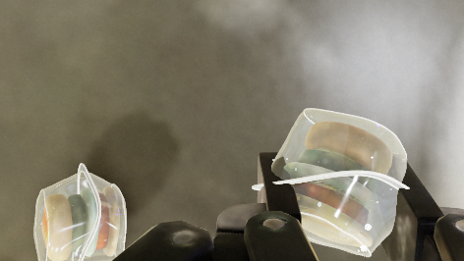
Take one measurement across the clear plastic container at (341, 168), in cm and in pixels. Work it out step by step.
Real size ~ 3.5 cm
Edge pixels: (320, 244), (357, 115)
Size in pixels = sqrt((357 - 320)**2 + (244 - 115)**2) = 134 px
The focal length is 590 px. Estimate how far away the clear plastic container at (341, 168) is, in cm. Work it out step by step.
Depth = focal length * real size / size in pixels = 590 * 3.5 / 134 = 15.4 cm
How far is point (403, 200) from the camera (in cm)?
14.1
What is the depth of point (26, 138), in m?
0.25
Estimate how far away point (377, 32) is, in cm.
25.2
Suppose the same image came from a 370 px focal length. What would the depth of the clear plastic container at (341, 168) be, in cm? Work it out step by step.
Depth = focal length * real size / size in pixels = 370 * 3.5 / 134 = 9.7 cm
